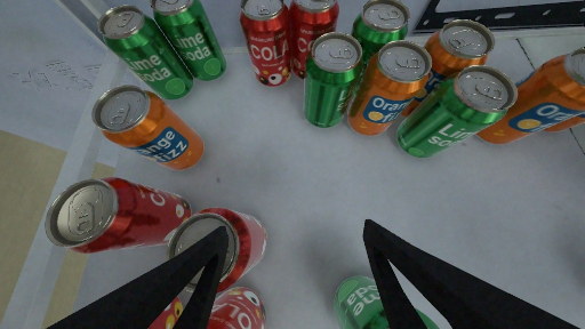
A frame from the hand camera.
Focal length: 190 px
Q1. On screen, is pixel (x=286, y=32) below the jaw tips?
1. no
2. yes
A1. 1

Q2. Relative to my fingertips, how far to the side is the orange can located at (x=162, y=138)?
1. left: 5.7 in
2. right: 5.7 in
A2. 1

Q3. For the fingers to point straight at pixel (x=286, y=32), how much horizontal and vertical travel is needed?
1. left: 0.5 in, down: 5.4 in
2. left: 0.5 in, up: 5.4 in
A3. 2

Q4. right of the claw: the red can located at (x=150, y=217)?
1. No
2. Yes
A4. 1

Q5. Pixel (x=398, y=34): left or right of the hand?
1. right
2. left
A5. 1

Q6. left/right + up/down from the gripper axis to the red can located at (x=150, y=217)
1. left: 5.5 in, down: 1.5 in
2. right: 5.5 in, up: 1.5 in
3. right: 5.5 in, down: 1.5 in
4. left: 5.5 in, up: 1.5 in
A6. 1

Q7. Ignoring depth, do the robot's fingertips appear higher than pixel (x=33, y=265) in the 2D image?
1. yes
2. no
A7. 1

